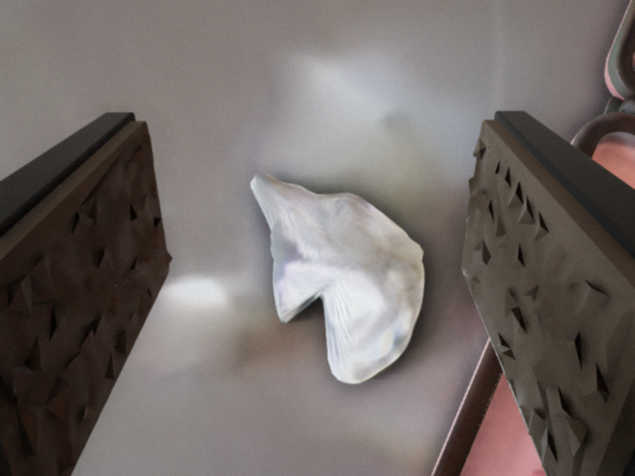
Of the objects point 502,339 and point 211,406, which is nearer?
point 502,339

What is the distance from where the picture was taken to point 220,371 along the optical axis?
0.410 ft

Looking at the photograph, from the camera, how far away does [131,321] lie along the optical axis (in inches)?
2.75

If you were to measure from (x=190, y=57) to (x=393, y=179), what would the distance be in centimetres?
5.8

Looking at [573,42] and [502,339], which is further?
[573,42]

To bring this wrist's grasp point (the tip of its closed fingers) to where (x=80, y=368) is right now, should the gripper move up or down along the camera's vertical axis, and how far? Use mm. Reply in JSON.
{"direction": "down", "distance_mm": 19}

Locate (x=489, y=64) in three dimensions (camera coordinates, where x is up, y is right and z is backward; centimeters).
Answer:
(4.2, 4.2, -13.4)

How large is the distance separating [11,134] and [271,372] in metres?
0.09

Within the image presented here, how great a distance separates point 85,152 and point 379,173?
0.261ft

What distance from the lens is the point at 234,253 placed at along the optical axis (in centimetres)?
12.9

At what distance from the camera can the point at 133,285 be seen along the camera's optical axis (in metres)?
0.07

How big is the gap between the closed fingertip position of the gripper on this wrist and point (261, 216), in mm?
49

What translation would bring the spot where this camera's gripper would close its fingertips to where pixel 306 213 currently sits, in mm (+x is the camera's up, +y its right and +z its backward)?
(-1, -2, -32)

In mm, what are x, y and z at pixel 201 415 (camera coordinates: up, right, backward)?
(-40, -26, -124)

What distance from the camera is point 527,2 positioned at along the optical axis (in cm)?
13.6

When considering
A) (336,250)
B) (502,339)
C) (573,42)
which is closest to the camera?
(502,339)

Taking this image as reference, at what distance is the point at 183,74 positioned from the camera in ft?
0.44

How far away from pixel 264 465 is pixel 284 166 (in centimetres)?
6.8

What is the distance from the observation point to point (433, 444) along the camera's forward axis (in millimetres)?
122

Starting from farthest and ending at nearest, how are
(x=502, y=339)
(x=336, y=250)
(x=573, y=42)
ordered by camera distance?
(x=573, y=42), (x=336, y=250), (x=502, y=339)

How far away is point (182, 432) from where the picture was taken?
4.86 inches

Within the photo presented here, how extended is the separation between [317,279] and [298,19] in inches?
2.64

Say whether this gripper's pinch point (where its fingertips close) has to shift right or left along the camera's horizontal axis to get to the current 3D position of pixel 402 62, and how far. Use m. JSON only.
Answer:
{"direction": "right", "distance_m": 0.021}

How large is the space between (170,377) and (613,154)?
4.44 inches

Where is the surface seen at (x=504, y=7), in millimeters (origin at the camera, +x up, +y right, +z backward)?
(57, 46, -136)

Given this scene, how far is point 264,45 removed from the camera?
0.445 ft

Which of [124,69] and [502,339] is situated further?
[124,69]
